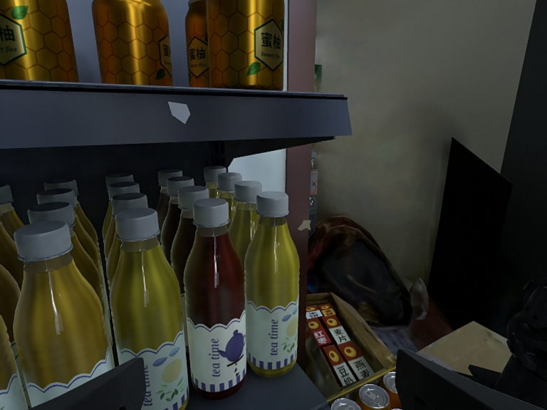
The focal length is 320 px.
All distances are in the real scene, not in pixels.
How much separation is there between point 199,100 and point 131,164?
30.4 cm

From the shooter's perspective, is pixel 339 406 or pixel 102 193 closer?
pixel 102 193

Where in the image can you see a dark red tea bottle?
(211, 342)

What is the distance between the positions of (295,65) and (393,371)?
0.668 m

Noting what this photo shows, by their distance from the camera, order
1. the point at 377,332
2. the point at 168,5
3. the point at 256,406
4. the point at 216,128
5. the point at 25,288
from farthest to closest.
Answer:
the point at 377,332 > the point at 168,5 > the point at 256,406 > the point at 25,288 > the point at 216,128

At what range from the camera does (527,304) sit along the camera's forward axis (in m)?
0.328

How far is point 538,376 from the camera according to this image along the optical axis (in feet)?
1.026

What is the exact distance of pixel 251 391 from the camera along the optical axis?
1.136 feet

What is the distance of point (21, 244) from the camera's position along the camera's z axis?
8.75 inches

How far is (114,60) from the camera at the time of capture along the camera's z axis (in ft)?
0.930

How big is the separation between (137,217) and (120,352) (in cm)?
12.4

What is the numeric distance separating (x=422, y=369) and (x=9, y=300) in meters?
0.330

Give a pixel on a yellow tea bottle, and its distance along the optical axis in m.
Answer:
(265,326), 0.342 m

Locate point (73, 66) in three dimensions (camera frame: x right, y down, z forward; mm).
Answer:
(-173, -120, 279)

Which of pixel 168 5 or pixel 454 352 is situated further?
pixel 454 352

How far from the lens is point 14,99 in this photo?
15.4 centimetres

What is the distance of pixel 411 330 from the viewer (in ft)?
5.207

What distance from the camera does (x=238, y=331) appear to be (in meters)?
0.324

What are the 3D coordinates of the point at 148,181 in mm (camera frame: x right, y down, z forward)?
(-184, -35, 474)
